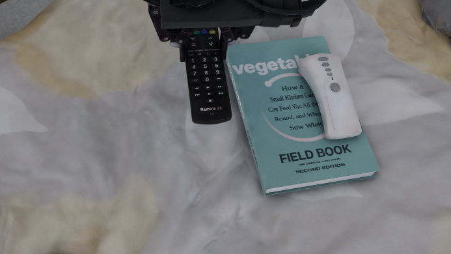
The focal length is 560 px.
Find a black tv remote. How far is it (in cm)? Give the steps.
Pixel: (213, 79)
Edges: (186, 78), (225, 73)
Apparent size = sqrt((225 - 186)^2 + (78 - 73)^2) = 39 px
Real size: about 4.9 cm
Depth = focal length * real size / apparent size = 560 * 4.9 / 39 = 70.4 cm
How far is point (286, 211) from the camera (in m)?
0.727
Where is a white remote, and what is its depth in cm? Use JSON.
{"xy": [322, 81], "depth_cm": 78.5}
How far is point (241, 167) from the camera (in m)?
0.757
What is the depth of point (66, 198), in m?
0.706
